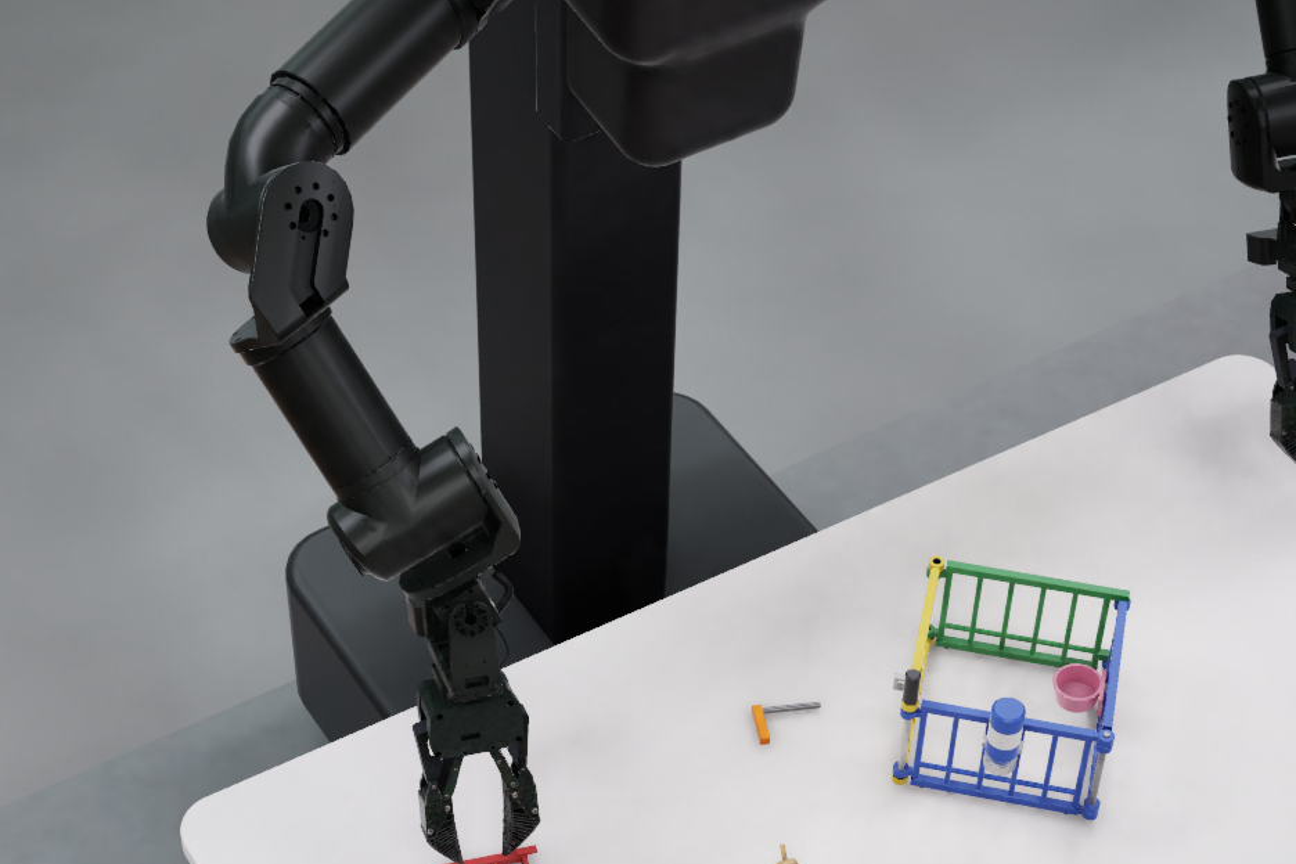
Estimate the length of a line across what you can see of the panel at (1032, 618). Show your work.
Physical size ≈ 14.5 cm
Edge pixels: (941, 603), (1104, 630)
Apparent size = √((1104 − 941)² + (630 − 603)²) = 165 px
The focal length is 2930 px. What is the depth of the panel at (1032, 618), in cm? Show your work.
Distance = focal length × physical size ÷ apparent size = 2930 × 14.5 ÷ 165 = 257.5 cm
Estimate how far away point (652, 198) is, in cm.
290.7
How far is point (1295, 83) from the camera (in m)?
2.629
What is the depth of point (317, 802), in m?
2.604
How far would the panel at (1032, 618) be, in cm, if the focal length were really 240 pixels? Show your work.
Distance = focal length × physical size ÷ apparent size = 240 × 14.5 ÷ 165 = 21.1 cm
